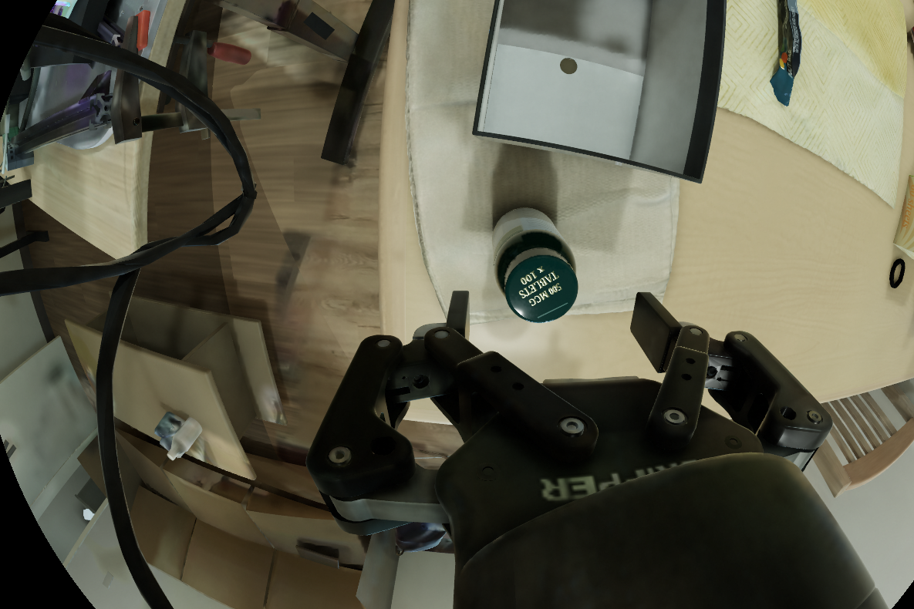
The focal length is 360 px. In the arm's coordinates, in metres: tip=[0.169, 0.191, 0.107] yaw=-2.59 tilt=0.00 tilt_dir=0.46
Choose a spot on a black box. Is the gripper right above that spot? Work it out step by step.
Black box: pixel (652, 1)
Spot straight below the gripper: (546, 288)
Gap right in the picture ≈ 0.094 m
Gap up in the picture ≈ 0.206 m
Picture right, in the arm's axes = (cos(yaw), sin(yaw)) = (cos(-2.59), sin(-2.59)) = (-0.852, -0.524)
Picture up, in the arm's axes = (-sin(yaw), cos(yaw)) = (0.524, -0.852)
Move = gap right × picture right + gap up × picture up = 0.094 × (-0.852, -0.524) + 0.206 × (0.524, -0.852) = (0.028, -0.225) m
New position = tip + move = (0.169, 0.191) + (0.028, -0.225) = (0.197, -0.034) m
Length of the move = √(0.028² + (-0.225)²) = 0.227 m
Lined up (within 0.02 m)? 0.227 ≥ 0.02, so no
